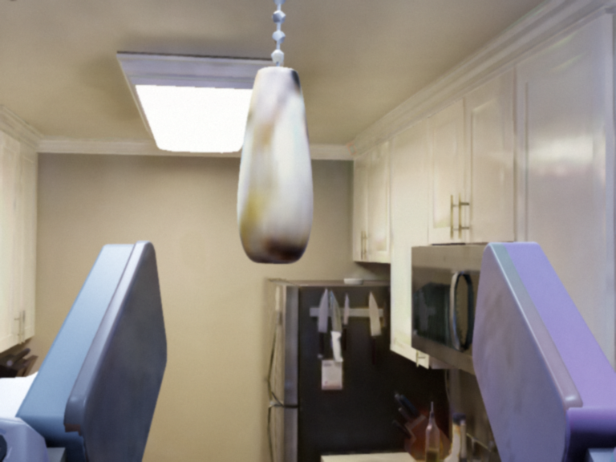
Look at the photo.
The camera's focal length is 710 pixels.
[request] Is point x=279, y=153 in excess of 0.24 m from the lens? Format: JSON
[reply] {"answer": false}
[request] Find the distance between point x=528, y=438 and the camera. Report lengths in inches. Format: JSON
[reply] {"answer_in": 3.1}
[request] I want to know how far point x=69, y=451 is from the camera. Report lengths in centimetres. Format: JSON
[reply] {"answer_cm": 6.7}
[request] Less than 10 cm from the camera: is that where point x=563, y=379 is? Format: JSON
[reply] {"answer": true}
